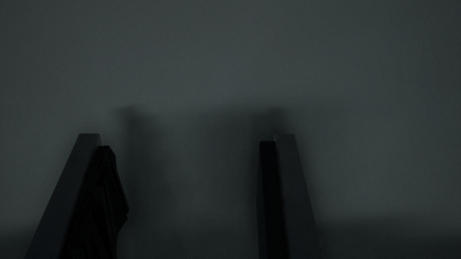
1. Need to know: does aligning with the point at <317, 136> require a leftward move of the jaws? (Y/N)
N.
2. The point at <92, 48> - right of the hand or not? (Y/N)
N.
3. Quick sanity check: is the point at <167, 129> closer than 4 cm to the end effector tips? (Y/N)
Y.
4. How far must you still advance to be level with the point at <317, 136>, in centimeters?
About 2.0 cm.
